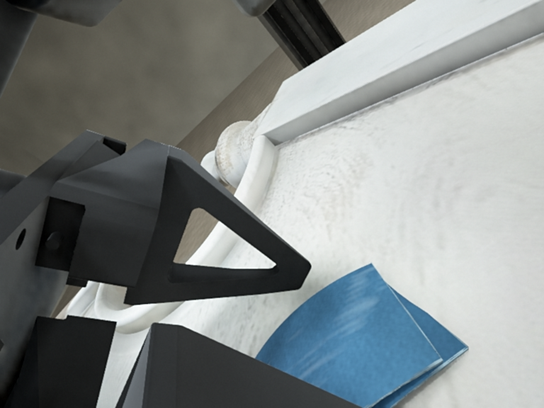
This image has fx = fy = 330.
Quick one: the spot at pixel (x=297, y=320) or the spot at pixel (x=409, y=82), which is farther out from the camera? the spot at pixel (x=409, y=82)
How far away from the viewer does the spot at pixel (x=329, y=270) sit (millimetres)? about 160 mm
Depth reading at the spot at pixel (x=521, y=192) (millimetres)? about 121 mm
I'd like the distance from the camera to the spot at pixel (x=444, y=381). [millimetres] about 100 mm
